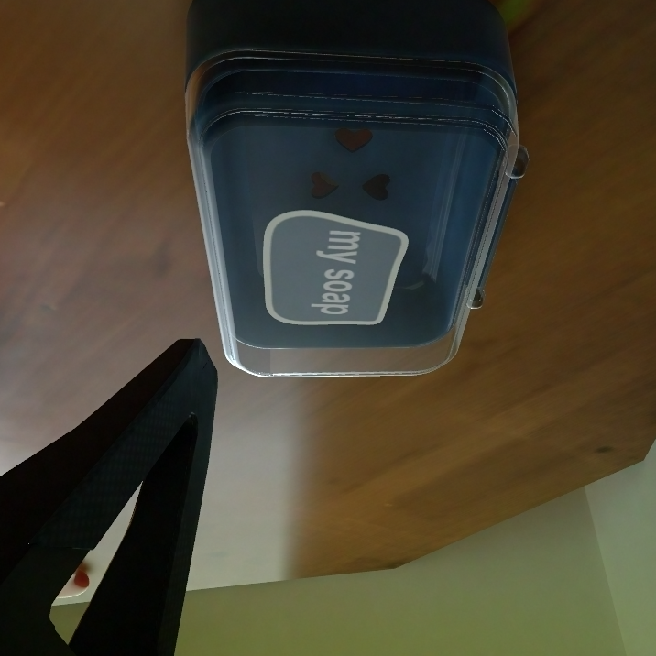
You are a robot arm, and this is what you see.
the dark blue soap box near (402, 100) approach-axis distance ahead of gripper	0.054 m
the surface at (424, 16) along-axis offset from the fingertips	0.082 m
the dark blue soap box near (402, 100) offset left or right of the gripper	left by 0.009 m
